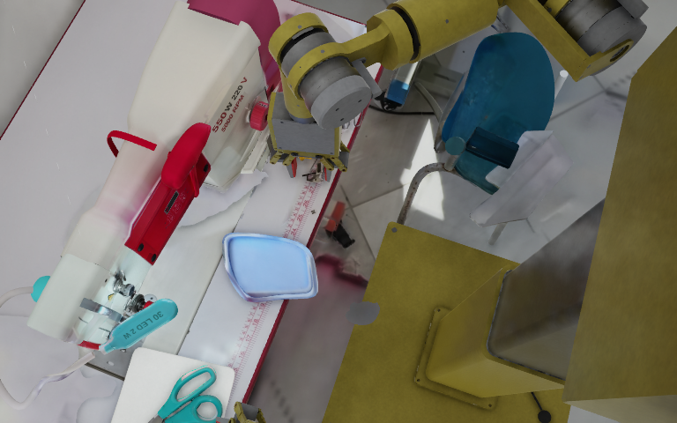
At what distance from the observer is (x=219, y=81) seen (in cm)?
80.0

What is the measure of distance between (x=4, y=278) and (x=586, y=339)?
2.788 ft

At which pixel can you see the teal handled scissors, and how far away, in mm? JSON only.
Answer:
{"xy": [186, 417], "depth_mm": 874}

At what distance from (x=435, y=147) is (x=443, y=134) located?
11.8 cm

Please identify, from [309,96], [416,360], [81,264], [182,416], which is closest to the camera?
[309,96]

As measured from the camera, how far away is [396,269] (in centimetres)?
143.3

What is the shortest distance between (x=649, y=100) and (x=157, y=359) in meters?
0.73

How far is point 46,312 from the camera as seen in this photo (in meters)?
0.69

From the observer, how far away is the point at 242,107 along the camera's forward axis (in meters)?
0.89

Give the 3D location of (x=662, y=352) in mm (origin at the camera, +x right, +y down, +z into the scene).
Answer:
(178, 78, 340)

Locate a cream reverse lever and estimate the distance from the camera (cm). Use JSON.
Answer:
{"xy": [257, 151], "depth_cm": 94.4}

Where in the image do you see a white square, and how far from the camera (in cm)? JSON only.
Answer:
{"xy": [144, 390], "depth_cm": 89.5}

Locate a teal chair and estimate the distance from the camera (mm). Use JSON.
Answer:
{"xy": [503, 100], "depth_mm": 1432}

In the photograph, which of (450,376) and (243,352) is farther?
(450,376)

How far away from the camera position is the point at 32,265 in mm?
955

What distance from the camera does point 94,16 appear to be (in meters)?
1.10

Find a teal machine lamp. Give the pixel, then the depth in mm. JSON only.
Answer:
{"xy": [152, 318], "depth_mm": 695}

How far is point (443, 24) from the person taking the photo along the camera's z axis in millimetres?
640

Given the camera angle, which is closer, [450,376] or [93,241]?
[93,241]

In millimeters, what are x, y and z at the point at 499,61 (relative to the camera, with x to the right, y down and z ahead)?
(380, -355, 1464)

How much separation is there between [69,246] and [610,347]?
579 mm

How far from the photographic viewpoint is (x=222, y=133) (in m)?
0.85
